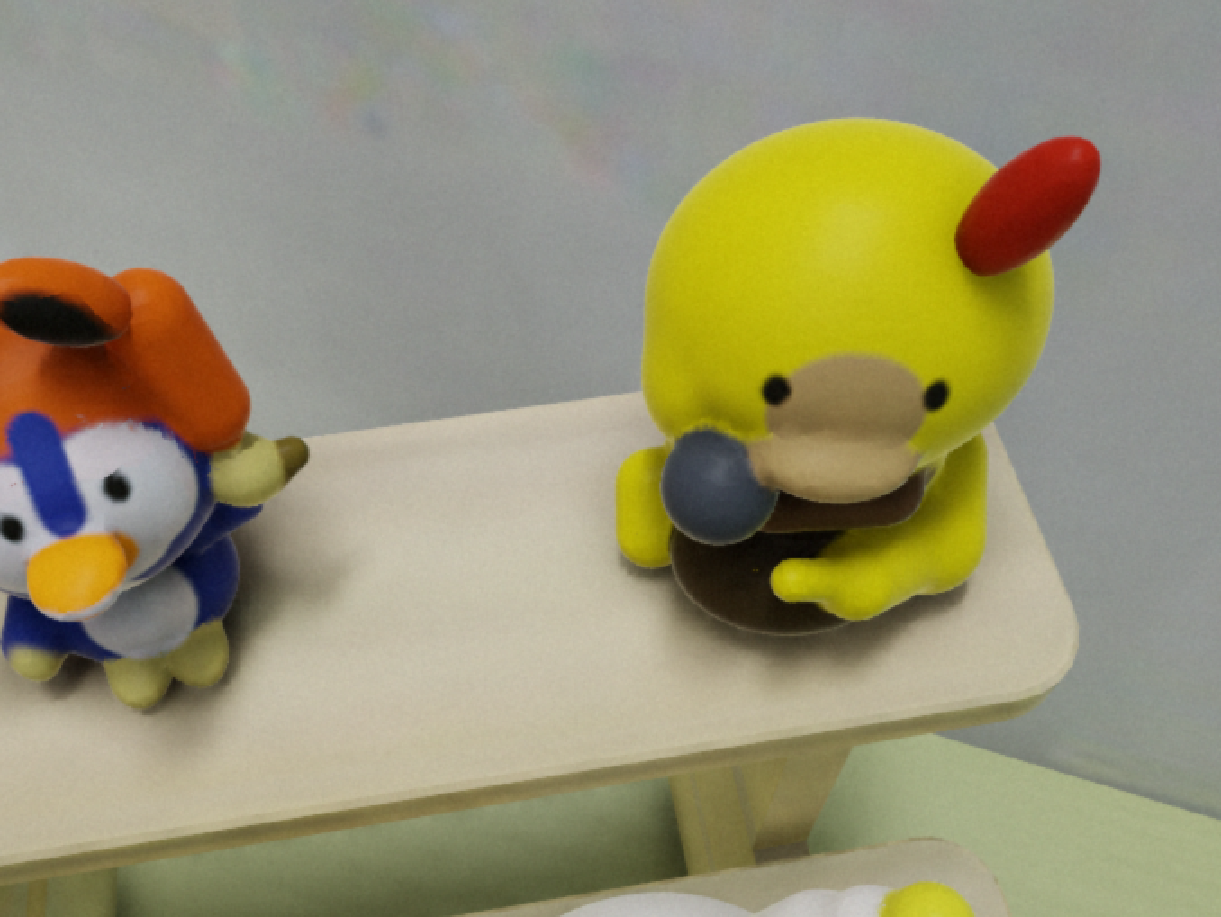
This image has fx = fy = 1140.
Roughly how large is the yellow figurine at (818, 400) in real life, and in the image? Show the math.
Real span ≈ 5.3 cm
Edges: (748, 630), (904, 122)
Span in pixels = √((904 - 748)² + (630 - 122)²) = 531 px
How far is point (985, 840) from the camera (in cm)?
27.3
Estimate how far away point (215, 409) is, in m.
0.107
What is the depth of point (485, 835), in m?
0.275
